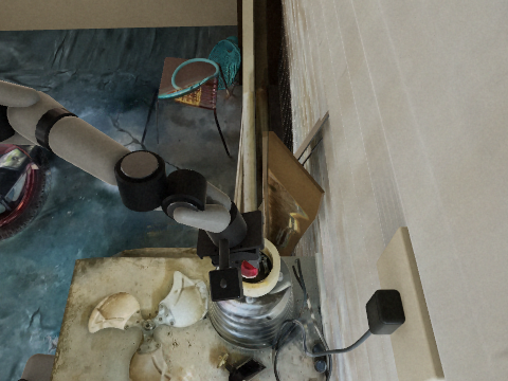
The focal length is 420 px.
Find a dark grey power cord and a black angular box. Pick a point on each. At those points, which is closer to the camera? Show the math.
Dark grey power cord: pixel (383, 323), depth ≈ 39.4 cm
Black angular box: pixel (247, 367), depth ≈ 77.2 cm
Compare the depths: 39.4 < 77.2
Closer: dark grey power cord
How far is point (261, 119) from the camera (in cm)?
179.7
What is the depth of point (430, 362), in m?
0.346
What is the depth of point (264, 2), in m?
1.801
